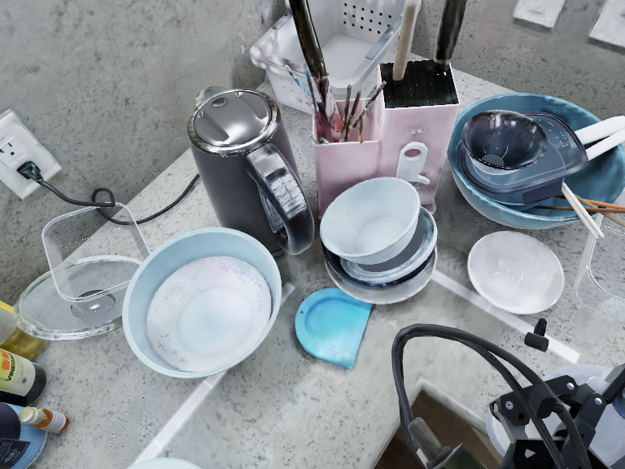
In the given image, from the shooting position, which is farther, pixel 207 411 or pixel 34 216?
pixel 34 216

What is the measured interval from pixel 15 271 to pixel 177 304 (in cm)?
27.2

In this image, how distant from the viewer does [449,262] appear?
2.204ft

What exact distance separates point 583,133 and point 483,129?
0.541ft

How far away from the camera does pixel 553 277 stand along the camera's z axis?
1.954 feet

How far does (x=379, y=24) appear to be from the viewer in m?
0.931

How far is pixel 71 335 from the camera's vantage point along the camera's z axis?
21.78 inches

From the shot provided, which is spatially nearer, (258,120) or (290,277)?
(258,120)

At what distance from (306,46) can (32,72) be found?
1.187 ft

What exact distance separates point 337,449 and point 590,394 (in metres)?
0.341

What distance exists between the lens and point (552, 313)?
2.022 ft

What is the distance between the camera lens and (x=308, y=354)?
61.2 centimetres

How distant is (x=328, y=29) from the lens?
97.4 centimetres

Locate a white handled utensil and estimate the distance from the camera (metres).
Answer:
[618,135], 0.629 metres

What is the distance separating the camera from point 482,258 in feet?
2.098

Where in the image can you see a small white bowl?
(528,287)

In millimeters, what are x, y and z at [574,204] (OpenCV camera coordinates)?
(371, -42, 589)

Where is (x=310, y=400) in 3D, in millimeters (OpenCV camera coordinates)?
(-3, 231, 579)

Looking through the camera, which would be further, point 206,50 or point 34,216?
point 206,50

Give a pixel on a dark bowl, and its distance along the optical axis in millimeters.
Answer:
[497,136], 657 millimeters
